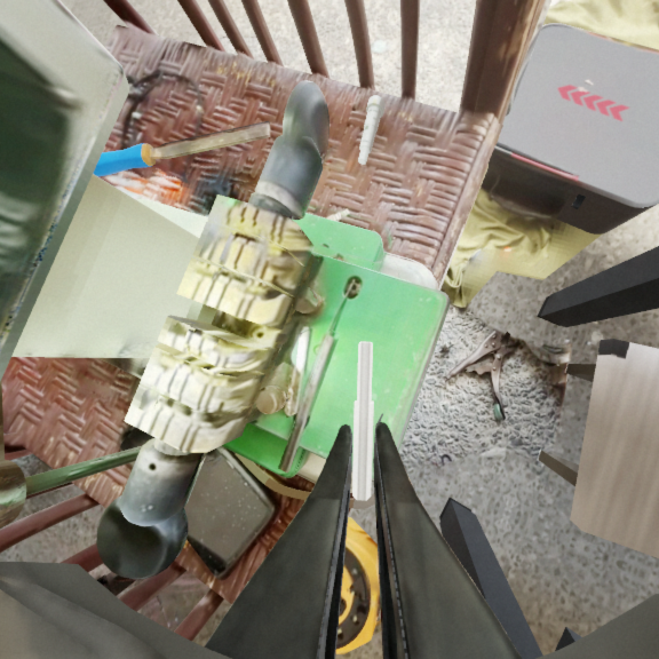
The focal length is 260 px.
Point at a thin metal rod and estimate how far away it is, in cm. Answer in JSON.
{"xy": [319, 376], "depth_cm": 14.1}
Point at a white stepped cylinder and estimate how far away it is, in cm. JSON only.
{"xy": [373, 111], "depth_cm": 24.0}
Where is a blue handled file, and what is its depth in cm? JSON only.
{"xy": [109, 159], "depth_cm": 28.6}
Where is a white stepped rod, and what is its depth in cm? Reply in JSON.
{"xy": [360, 405], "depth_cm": 10.1}
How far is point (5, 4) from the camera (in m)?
0.044
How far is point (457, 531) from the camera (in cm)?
43.1
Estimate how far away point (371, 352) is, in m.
0.098
